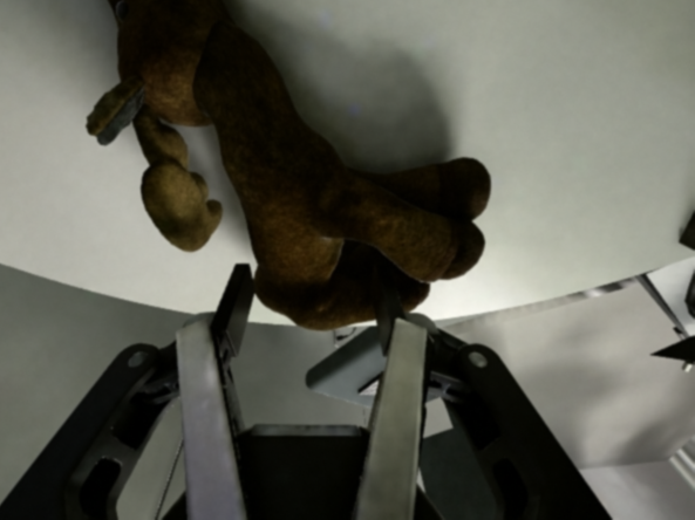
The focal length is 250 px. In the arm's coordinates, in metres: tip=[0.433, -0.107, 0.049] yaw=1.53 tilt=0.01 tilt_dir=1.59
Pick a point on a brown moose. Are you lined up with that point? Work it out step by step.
Brown moose: at (186, 68)
Where the gripper would land: (313, 225)
Error right in the image ≈ -0.043 m
Error up in the image ≈ 0.090 m
Image right, in the arm's axes = (cos(yaw), sin(yaw)) = (cos(1.53), sin(1.53)) = (0.041, 0.999)
Image up, in the arm's axes = (-sin(yaw), cos(yaw)) = (-0.999, 0.041)
Move = error right · image right + error up · image up = -0.043 · (0.041, 0.999) + 0.090 · (-0.999, 0.041) = (-0.092, -0.039) m
New position = tip + move = (0.433, -0.107) + (-0.092, -0.039) = (0.341, -0.146) m
Distance to move = √((-0.092)² + (-0.039)²) = 0.100 m
Lined up (within 0.02 m)? 0.100 ≥ 0.02, so no
